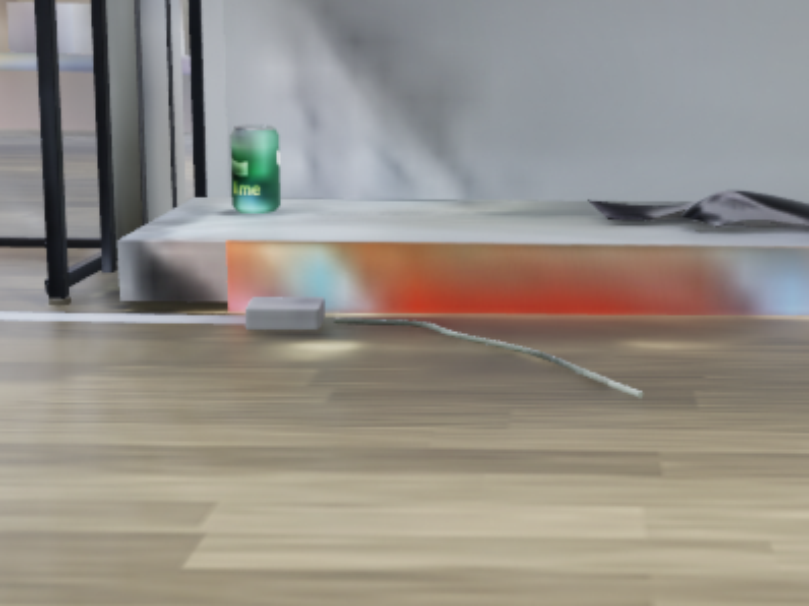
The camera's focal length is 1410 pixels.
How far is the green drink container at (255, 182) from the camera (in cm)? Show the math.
Physical size ≈ 11.3 cm
Edges: (255, 130), (255, 213)
Apparent size = 213 - 130 = 83 px
Distance = focal length * physical size / apparent size = 1410 * 11.3 / 83 = 192.0 cm
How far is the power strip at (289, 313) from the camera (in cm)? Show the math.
Physical size ≈ 8.9 cm
Edges: (245, 313), (325, 313)
Apparent size = 325 - 245 = 80 px
Distance = focal length * physical size / apparent size = 1410 * 8.9 / 80 = 156.9 cm
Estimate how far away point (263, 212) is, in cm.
191.4
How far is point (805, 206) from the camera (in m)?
1.88
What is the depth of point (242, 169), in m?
1.90
